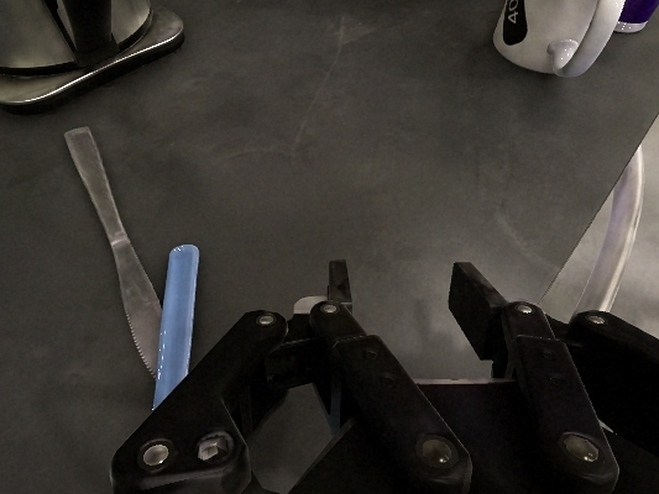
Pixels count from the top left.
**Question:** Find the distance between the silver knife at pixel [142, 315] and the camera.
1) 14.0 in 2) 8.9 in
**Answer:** 2

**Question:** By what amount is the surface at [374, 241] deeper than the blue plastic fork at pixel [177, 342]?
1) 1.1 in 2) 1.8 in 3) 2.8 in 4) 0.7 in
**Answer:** 2

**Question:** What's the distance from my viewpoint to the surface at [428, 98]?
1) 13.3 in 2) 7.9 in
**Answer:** 1

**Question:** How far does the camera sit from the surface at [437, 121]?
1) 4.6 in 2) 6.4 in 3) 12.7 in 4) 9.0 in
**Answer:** 3

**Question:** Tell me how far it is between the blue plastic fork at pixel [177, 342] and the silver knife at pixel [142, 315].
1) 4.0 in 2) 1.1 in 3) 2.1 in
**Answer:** 2

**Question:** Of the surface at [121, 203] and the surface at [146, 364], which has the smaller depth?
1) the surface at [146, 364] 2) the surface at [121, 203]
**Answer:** 1

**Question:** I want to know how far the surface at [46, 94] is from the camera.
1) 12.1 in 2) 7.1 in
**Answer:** 1

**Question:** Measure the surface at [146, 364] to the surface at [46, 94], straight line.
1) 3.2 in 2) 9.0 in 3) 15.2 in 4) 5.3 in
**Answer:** 2

